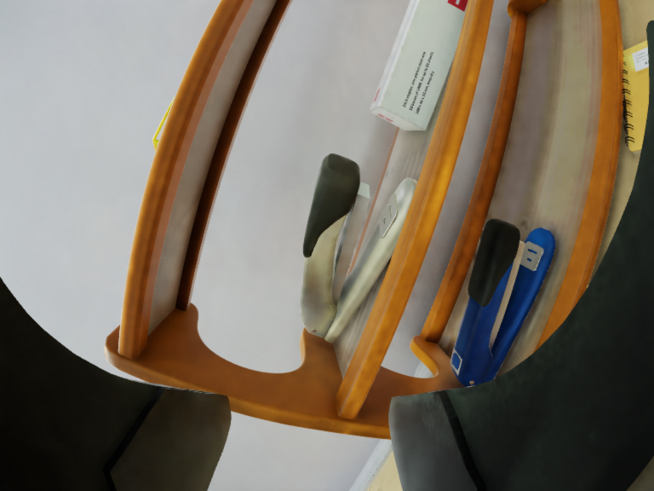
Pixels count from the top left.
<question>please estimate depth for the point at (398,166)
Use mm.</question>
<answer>~236 millimeters</answer>
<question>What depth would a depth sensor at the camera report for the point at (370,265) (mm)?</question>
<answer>~201 millimeters</answer>
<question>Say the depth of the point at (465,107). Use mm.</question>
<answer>~144 millimeters</answer>
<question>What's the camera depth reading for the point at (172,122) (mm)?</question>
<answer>~129 millimeters</answer>
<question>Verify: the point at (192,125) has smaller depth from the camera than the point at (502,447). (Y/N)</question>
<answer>N</answer>
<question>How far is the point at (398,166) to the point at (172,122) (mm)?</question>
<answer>~167 millimeters</answer>
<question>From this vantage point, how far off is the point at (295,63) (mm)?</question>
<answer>~317 millimeters</answer>
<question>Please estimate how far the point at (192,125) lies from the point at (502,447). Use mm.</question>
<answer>~165 millimeters</answer>
